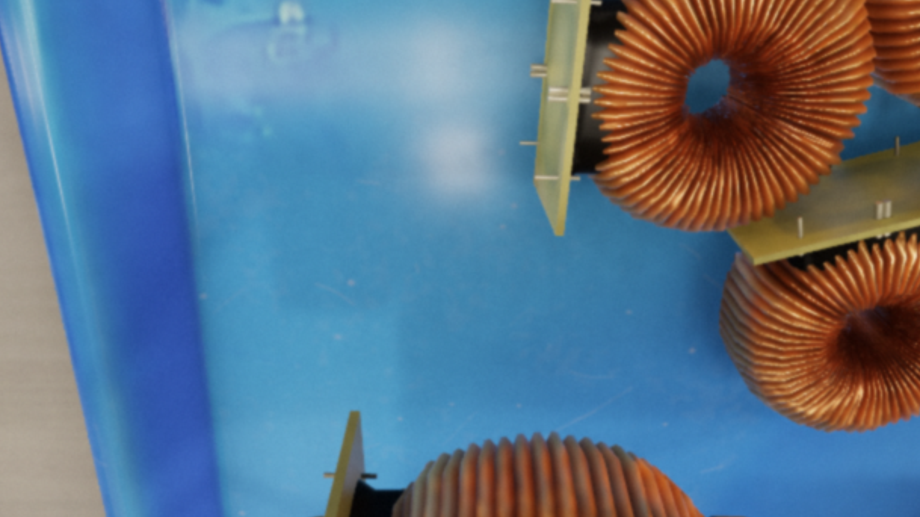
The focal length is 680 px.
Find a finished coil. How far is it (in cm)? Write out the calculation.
Position in the image: (703, 12)
Edge pixels: (542, 81), (869, 73)
Apparent size = sqrt((869 - 542)^2 + (81 - 73)^2) = 327 px
Physical size: about 5.7 cm
Distance = focal length * physical size / apparent size = 680 * 5.7 / 327 = 11.9 cm
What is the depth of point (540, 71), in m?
0.138
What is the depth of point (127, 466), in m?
0.159
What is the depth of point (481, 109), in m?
0.146
